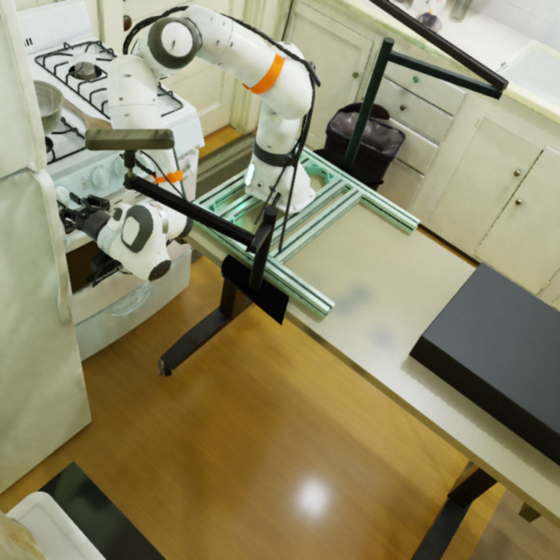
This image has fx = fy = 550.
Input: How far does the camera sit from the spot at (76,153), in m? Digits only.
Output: 1.48
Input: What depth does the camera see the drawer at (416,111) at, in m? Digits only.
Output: 2.58
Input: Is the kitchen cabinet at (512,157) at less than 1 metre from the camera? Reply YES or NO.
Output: NO.
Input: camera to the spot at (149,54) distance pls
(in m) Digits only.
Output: 1.21
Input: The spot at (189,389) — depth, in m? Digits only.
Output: 2.12
